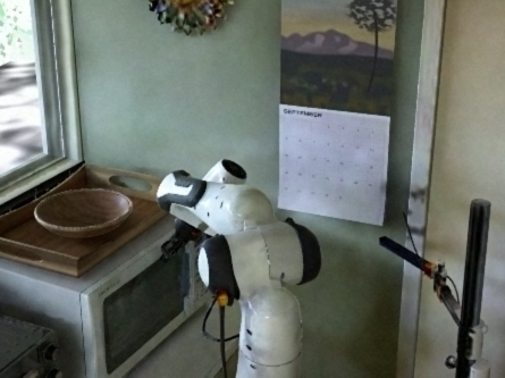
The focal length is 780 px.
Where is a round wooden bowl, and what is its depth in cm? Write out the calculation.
Position in the image: (89, 213)
Edges: (34, 212), (130, 212)
Apparent size = 130 - 34 = 96 px
Physical size ~ 24.6 cm
Depth = focal length * physical size / apparent size = 780 * 24.6 / 96 = 199.9 cm
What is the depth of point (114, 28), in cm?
226.0
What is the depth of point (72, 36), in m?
2.327
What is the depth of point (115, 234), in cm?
202.6
